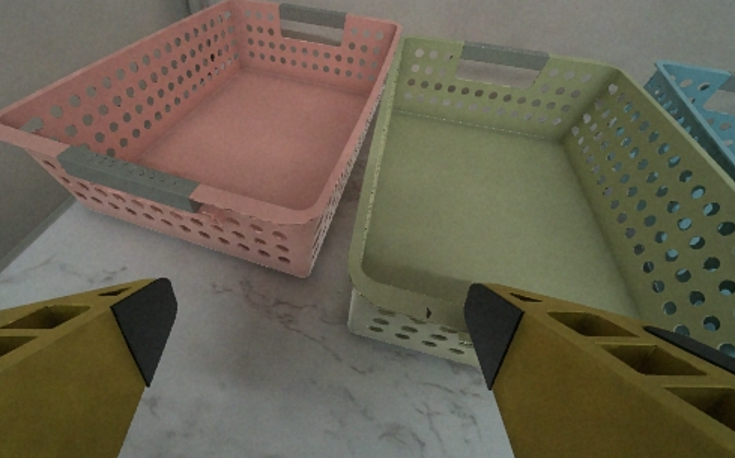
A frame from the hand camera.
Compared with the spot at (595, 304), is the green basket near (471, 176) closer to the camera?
No
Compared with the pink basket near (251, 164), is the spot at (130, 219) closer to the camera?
Yes
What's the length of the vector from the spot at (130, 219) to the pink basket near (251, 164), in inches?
4.3 inches
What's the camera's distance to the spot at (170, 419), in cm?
15.2 centimetres
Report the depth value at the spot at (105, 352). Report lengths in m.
0.062 metres
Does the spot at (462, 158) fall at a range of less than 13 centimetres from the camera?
No
